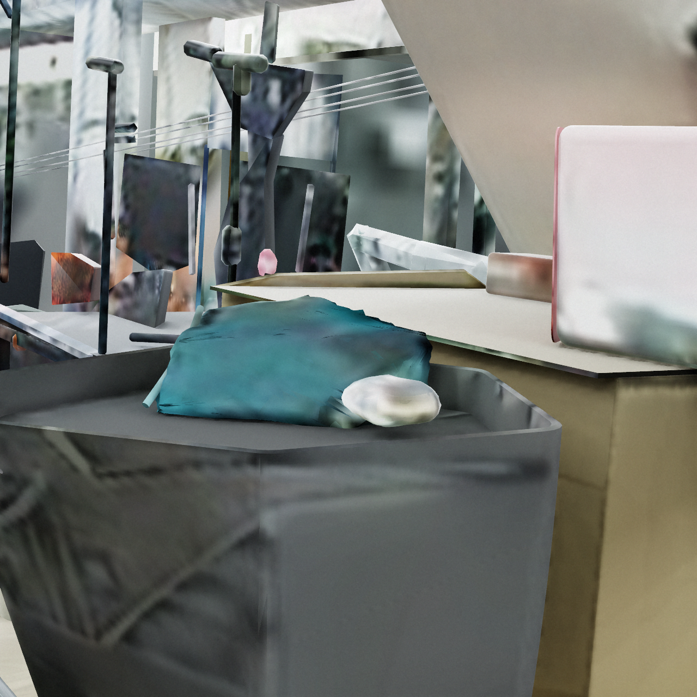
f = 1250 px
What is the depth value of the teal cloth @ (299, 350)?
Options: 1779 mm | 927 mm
927 mm
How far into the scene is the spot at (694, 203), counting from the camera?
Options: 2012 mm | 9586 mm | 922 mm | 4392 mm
922 mm
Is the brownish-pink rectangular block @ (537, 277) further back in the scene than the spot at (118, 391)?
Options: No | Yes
Yes
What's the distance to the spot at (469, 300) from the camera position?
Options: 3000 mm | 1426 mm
1426 mm
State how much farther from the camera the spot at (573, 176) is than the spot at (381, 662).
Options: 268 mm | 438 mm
268 mm
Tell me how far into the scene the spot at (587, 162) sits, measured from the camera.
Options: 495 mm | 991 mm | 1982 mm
991 mm
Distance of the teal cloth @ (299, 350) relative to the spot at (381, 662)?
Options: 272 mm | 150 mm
272 mm
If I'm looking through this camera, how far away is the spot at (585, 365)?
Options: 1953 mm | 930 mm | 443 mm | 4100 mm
930 mm
